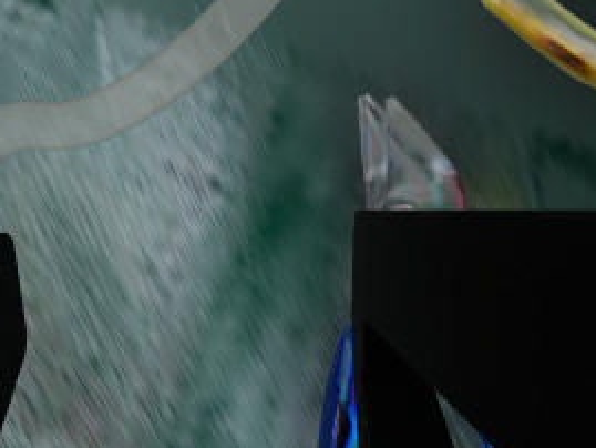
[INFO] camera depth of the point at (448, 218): 3.9 centimeters
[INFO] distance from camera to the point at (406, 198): 14.3 centimeters
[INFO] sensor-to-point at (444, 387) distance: 4.0 centimeters
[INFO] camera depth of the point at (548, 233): 2.5 centimeters
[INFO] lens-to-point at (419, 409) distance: 7.0 centimeters
